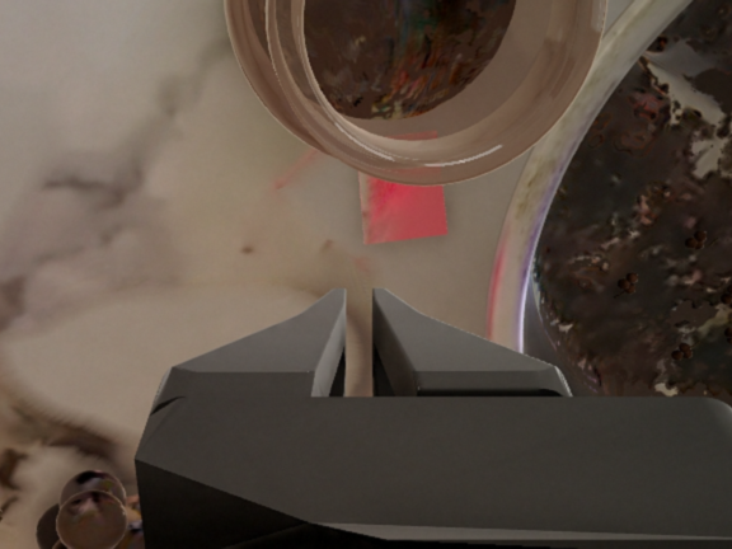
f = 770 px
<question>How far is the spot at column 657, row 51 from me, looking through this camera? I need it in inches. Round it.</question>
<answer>~11 inches</answer>
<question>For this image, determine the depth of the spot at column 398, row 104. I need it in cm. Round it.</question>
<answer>~21 centimeters</answer>
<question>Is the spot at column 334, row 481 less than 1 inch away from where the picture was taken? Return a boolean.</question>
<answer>False</answer>
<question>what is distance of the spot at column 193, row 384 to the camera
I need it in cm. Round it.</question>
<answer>~9 centimeters</answer>
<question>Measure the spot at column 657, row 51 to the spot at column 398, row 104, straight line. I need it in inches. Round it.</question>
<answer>~5 inches</answer>
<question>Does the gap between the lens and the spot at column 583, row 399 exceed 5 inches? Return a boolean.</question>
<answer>False</answer>
